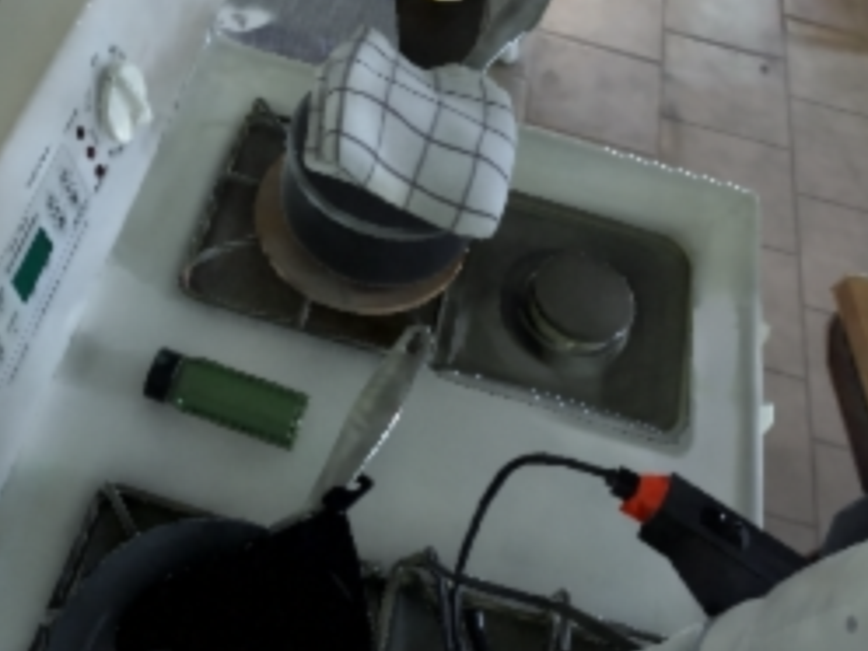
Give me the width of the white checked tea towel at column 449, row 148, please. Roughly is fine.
0.16 m
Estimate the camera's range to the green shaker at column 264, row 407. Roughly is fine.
0.75 m
